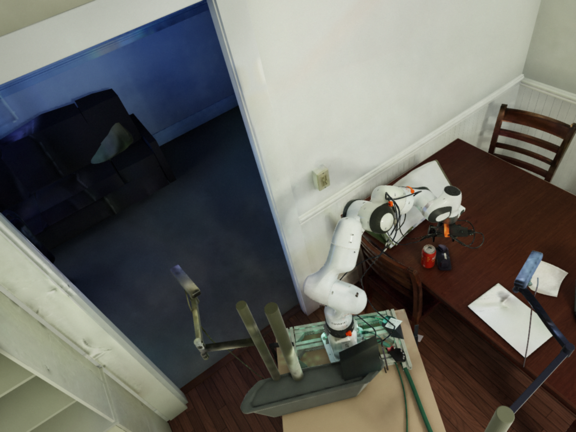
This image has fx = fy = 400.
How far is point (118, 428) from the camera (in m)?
1.733
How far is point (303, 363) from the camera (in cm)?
173.8
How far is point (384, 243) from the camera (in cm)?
214.2
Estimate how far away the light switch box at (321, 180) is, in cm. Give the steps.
True size: about 12.7 cm
Edges: (319, 165), (323, 189)
Size in pixels = sqrt((323 - 319)^2 + (189 - 165)^2) = 24 px
Depth = focal length * true size / size in pixels = 400 * 12.7 / 24 = 211.7 cm
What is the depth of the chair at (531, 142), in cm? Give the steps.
True size: about 35.6 cm
Edges: (524, 168), (539, 114)
Size in pixels = sqrt((539 - 524)^2 + (168 - 114)^2) = 56 px
Depth = focal length * true size / size in pixels = 400 * 35.6 / 56 = 254.3 cm
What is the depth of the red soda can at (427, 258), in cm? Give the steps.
True size: about 12.3 cm
Edges: (427, 268), (429, 244)
Size in pixels = sqrt((429 - 427)^2 + (268 - 244)^2) = 24 px
Depth = focal length * true size / size in pixels = 400 * 12.3 / 24 = 205.0 cm
